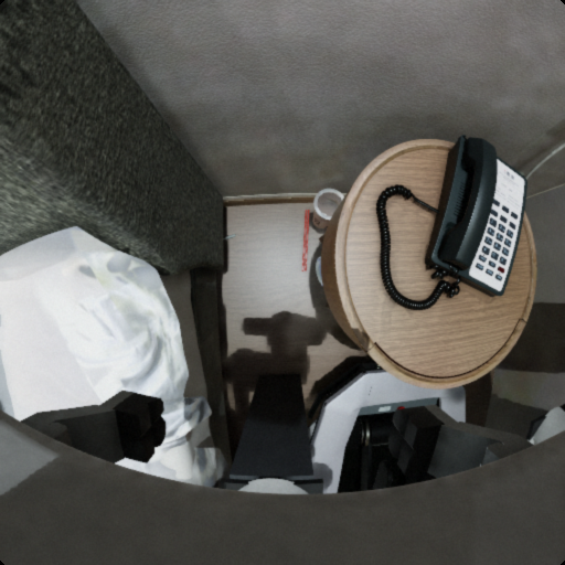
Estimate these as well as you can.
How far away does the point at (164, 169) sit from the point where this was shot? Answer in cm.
Depth: 38.0 cm.

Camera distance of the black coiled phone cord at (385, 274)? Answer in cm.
Looks like 34.2 cm.

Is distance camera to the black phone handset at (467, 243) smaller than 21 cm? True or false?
false

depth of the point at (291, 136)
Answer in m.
Approximately 0.473 m.

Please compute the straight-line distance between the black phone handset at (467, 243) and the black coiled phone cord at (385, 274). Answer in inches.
Around 4.7 in.

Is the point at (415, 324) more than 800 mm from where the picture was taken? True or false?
false

